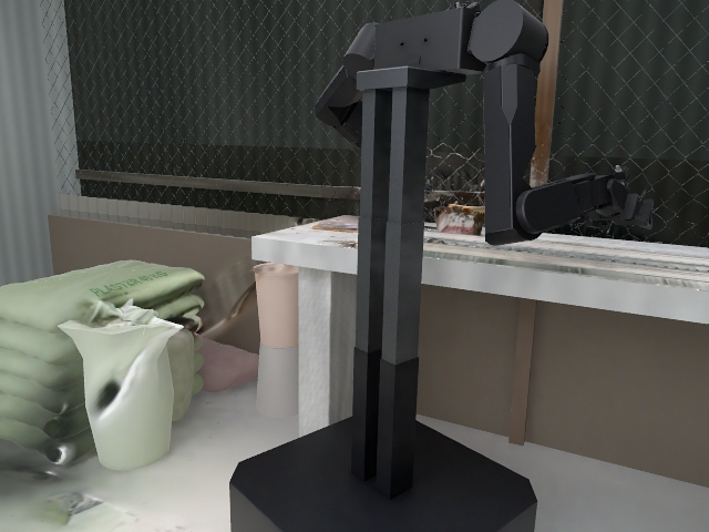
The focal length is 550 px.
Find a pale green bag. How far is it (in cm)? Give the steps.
Pixel: (120, 384)
Edge pixels: (115, 308), (161, 458)
Apparent span = sqrt((161 - 115)^2 + (458 - 308)^2) = 157 px
True span: about 54.8 cm
Distance from the camera = focal length * true span / apparent span = 550 * 54.8 / 157 = 192.0 cm
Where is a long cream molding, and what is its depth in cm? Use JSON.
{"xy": [665, 273], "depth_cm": 124.6}
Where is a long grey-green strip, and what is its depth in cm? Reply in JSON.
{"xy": [568, 268], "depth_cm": 130.0}
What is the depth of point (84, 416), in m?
1.885
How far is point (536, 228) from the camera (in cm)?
100.7
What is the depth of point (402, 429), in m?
1.325
